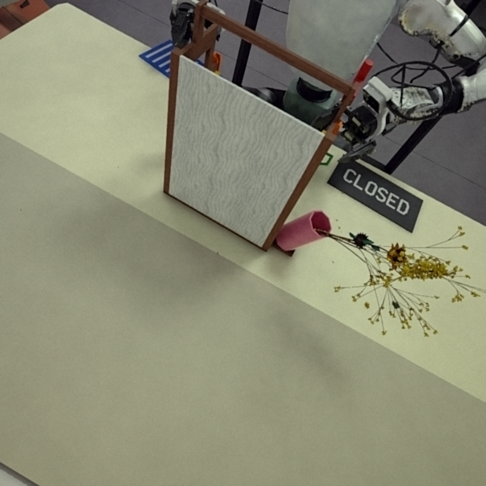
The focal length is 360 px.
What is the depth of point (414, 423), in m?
0.560
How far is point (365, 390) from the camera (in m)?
0.568
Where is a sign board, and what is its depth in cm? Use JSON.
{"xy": [404, 215], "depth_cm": 76.4}
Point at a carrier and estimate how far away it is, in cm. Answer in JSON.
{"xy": [212, 122], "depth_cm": 47.6}
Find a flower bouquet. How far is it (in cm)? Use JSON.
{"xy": [362, 240], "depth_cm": 50.3}
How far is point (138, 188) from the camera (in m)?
0.654
